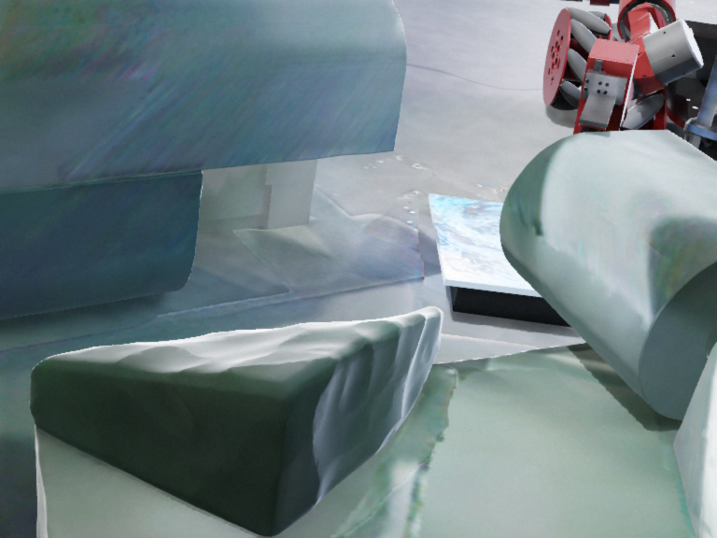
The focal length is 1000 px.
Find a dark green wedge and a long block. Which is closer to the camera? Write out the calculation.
Dark green wedge: pixel (203, 397), depth ≈ 58.7 cm
Long block: pixel (83, 243), depth ≈ 92.7 cm
Comparison: 58.7 < 92.7
Closer: dark green wedge
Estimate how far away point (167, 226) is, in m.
0.966
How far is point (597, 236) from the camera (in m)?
0.794
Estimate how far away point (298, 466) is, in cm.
59.5
